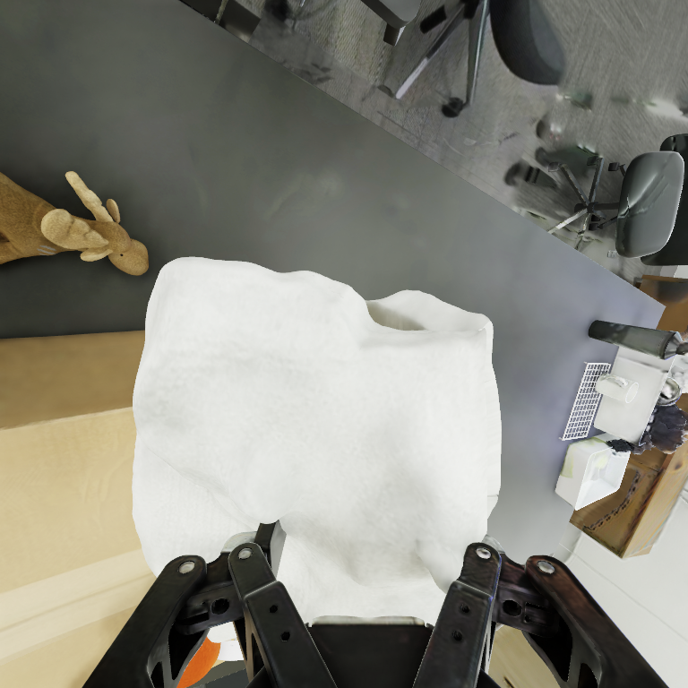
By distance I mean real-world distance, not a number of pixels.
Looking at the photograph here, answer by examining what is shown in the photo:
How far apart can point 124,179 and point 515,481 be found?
1.38 metres

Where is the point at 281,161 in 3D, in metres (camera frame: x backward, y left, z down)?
(-0.527, 0.097, -0.283)

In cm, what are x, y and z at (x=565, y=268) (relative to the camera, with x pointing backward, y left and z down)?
(-98.1, -64.1, -21.9)

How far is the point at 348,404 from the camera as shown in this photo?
0.12 m

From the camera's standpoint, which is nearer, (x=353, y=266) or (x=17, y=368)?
(x=17, y=368)

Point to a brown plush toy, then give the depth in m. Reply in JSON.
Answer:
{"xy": [63, 229], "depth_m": 0.369}

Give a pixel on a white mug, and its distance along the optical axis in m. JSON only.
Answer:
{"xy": [614, 389], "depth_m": 1.209}

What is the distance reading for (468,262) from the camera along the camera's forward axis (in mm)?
786

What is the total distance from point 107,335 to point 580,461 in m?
1.55

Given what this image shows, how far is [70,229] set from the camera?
0.38 metres

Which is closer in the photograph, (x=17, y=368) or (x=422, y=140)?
(x=17, y=368)

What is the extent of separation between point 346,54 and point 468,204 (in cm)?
90.6

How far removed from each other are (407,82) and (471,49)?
0.38 meters

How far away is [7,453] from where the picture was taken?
9.81 inches

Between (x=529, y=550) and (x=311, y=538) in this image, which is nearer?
(x=311, y=538)

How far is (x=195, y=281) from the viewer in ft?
0.40

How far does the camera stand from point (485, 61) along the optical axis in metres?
1.49

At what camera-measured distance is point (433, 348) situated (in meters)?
0.12

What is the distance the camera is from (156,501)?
16.7 centimetres
